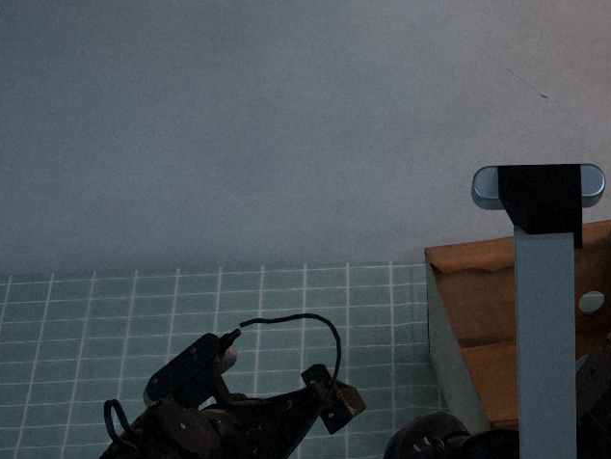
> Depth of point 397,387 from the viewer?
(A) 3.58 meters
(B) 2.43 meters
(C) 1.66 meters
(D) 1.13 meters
B
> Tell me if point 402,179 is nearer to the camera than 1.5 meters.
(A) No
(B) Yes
A
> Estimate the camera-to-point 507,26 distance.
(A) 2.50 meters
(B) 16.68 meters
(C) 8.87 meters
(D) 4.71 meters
A
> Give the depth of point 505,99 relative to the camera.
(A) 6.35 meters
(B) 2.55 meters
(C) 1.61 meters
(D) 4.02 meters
B
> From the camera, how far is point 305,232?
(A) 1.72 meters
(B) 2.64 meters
B
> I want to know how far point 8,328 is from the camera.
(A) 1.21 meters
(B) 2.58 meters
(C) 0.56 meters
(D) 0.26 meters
B
